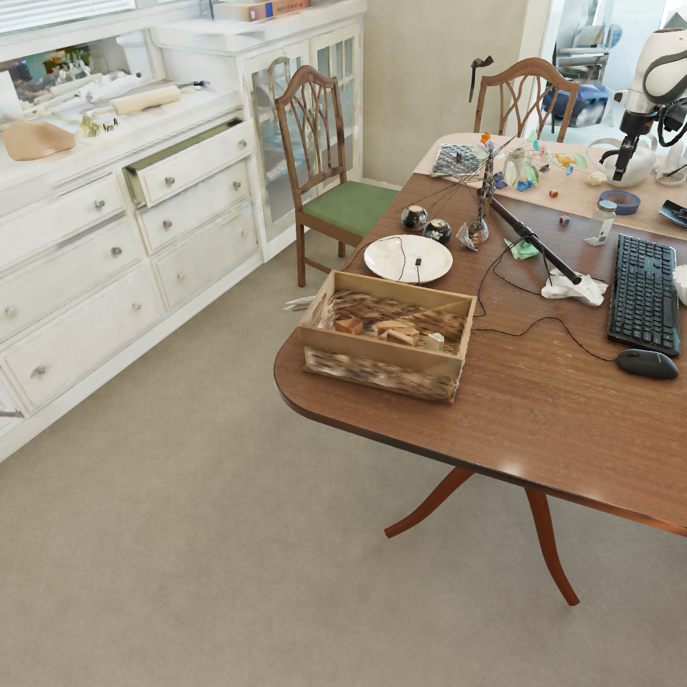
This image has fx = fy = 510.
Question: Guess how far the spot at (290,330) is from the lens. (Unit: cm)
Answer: The depth is 233cm.

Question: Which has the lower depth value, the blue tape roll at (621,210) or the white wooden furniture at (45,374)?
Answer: The blue tape roll, I think.

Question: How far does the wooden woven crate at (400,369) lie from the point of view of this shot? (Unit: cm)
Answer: Looks like 93cm.

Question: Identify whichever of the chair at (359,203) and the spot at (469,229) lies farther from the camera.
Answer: It would be the chair at (359,203).

